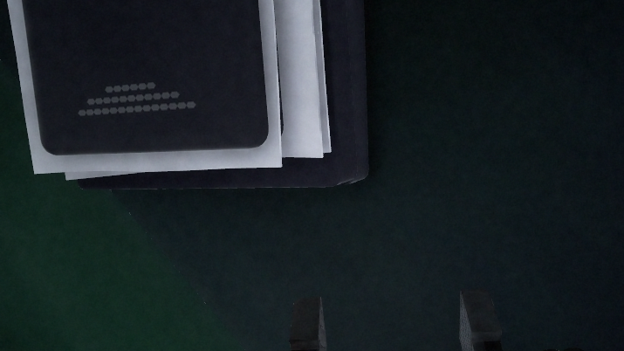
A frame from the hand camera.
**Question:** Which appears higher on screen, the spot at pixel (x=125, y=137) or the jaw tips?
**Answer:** the spot at pixel (x=125, y=137)

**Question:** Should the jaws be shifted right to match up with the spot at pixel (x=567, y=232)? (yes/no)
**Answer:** yes

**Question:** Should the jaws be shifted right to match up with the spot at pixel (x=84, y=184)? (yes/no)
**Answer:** no

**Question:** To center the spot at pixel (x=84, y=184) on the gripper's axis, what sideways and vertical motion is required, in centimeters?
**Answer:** 15.6 to the left, 4.3 down

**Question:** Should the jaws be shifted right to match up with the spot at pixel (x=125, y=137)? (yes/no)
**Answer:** no

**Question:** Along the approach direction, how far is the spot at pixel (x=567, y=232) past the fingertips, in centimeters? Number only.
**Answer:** 10.4

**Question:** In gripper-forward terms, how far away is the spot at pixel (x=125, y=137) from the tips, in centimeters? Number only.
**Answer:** 10.8

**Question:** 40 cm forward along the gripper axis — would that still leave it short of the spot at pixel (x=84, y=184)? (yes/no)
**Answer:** no

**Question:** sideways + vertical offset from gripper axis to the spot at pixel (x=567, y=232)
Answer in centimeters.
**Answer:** 8.8 to the right, 3.4 down

